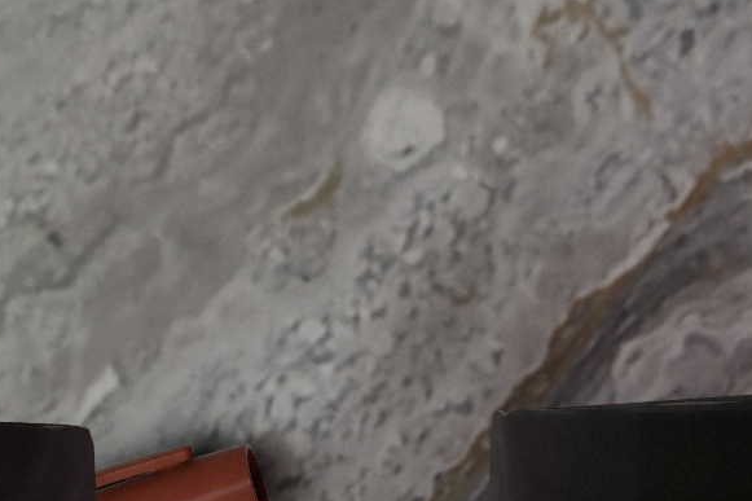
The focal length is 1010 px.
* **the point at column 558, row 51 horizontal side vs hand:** right
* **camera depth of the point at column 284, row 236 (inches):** 5.1
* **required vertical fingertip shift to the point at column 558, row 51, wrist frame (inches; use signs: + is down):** -1.5
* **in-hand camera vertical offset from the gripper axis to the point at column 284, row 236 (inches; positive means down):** -0.5
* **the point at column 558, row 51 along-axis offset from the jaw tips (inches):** 2.0
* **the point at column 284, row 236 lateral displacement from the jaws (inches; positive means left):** 0.2
